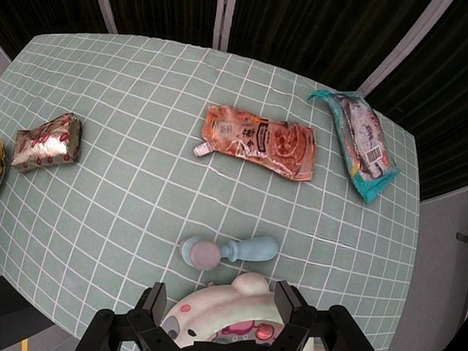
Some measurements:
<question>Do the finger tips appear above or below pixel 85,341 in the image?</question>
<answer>Above.</answer>
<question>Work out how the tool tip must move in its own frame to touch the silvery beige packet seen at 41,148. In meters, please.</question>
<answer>left: 0.294, up: 0.124, forward: 0.115</answer>
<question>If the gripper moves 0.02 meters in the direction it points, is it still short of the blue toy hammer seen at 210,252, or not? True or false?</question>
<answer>True.</answer>
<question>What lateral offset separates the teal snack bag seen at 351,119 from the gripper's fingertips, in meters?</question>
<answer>right: 0.246</answer>
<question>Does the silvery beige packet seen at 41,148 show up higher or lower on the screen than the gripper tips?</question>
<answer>Higher.</answer>
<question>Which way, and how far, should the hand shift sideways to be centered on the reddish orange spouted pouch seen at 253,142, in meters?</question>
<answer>right: 0.052</answer>
